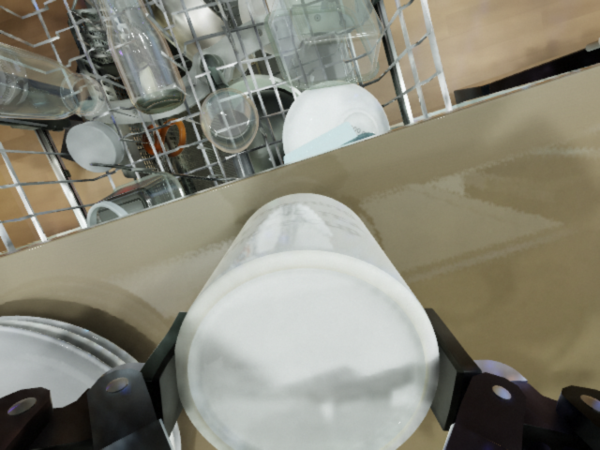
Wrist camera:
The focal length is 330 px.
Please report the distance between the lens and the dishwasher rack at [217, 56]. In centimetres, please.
About 51.7 centimetres
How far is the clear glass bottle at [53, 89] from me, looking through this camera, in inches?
About 15.0 inches
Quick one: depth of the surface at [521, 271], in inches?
About 9.3 inches
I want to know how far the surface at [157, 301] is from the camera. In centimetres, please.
About 23.6 centimetres
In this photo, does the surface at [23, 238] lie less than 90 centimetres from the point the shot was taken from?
Nope
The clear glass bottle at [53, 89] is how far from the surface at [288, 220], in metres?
About 0.412 metres
